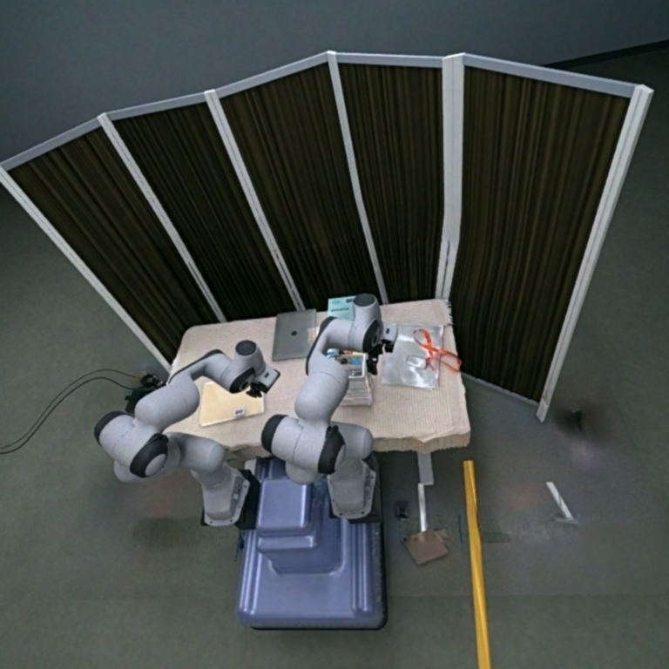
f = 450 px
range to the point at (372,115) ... 179 cm.
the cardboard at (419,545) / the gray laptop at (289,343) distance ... 116 cm.
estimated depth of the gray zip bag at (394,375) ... 194 cm.
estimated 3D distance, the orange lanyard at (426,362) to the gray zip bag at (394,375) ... 15 cm.
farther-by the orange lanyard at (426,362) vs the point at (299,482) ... 78 cm.
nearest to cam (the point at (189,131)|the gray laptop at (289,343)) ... The point at (189,131).
